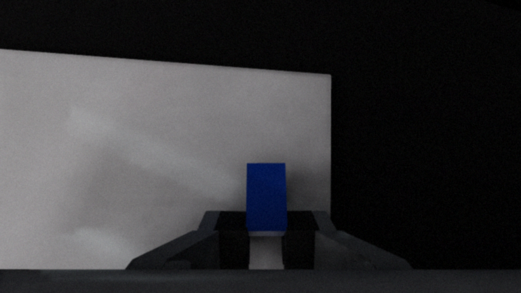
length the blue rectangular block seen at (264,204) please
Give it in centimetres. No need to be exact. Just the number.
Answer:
2
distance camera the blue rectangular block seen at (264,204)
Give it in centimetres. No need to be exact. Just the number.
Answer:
9
